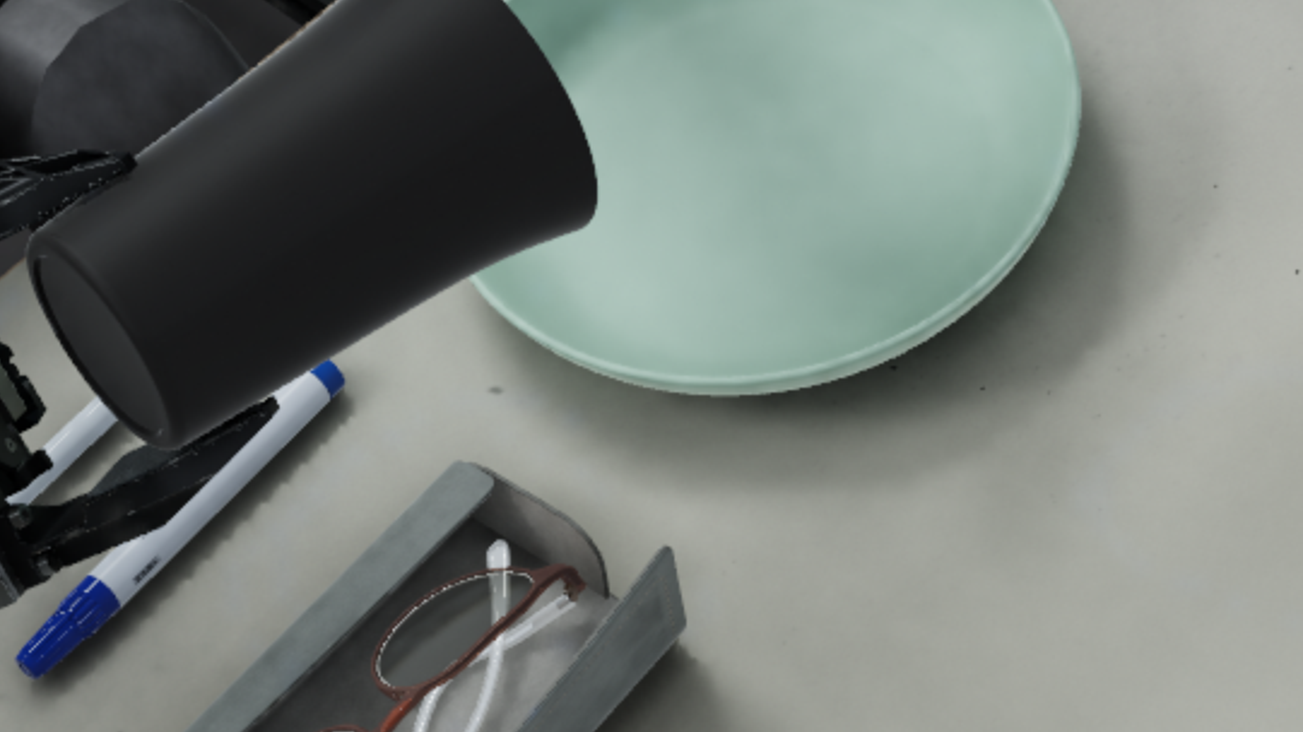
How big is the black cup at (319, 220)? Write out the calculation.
Actual span ≈ 13.6 cm
Opposite edges: (98, 399), (537, 45)
Apparent span = √((537 - 98)² + (399 - 45)²) = 564 px
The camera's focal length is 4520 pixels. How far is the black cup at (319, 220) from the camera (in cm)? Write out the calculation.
Distance = focal length · actual span / apparent span = 4520 · 13.6 / 564 = 109.0 cm
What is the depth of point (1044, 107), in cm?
134.0
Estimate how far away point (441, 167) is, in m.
1.074
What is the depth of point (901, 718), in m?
1.232
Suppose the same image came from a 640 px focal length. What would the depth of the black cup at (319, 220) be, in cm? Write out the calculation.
Distance = focal length · actual span / apparent span = 640 · 13.6 / 564 = 15.4 cm
